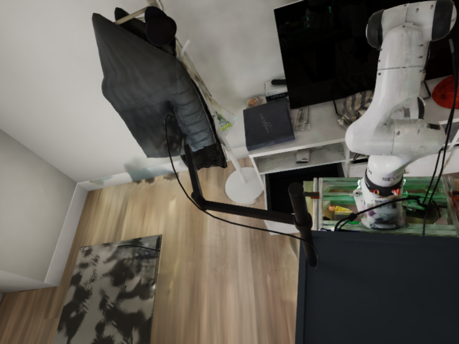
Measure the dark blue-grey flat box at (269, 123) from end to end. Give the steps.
True size ≈ 27.2 cm
Edge pixels: (244, 130), (290, 119)
Apparent size = √((290 − 244)² + (130 − 119)²) = 47 px
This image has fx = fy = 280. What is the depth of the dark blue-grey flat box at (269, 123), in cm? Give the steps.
Depth = focal length × true size / apparent size = 280 × 27.2 / 47 = 162.0 cm
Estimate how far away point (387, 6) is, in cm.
118.6
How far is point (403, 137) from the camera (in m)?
0.781
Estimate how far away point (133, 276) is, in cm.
206.6
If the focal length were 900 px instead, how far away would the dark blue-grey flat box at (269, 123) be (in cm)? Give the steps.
Depth = focal length × true size / apparent size = 900 × 27.2 / 47 = 520.9 cm
